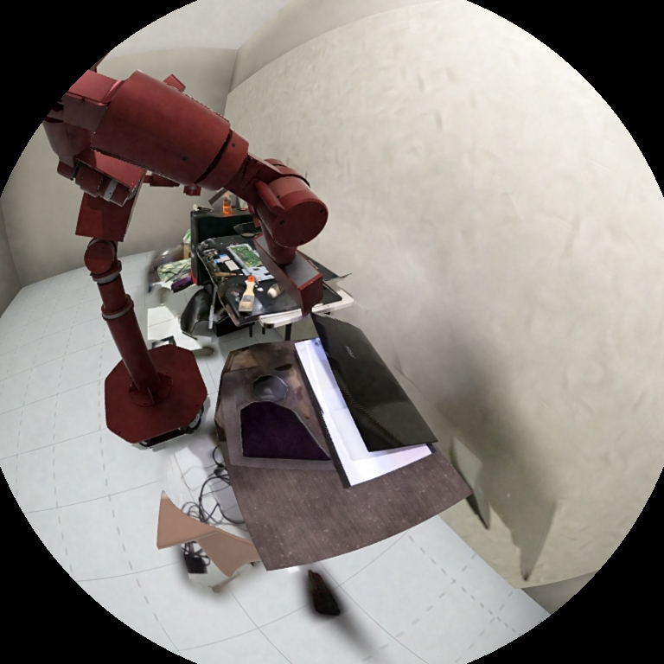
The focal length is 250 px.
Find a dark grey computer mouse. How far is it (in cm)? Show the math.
Position in the image: (277, 388)
Edges: (252, 386), (287, 390)
Apparent size = √((287 − 252)² + (390 − 386)²) = 35 px
Physical size ≈ 10.1 cm
Distance from the camera = focal length × physical size / apparent size = 250 × 10.1 / 35 = 72.1 cm
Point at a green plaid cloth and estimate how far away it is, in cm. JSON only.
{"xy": [175, 269], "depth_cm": 132.1}
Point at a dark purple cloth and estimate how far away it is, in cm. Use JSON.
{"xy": [264, 435], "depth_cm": 53.7}
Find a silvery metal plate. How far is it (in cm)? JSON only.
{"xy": [260, 271], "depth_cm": 87.1}
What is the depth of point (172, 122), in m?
0.093
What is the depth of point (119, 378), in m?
0.940
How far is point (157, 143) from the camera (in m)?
0.098
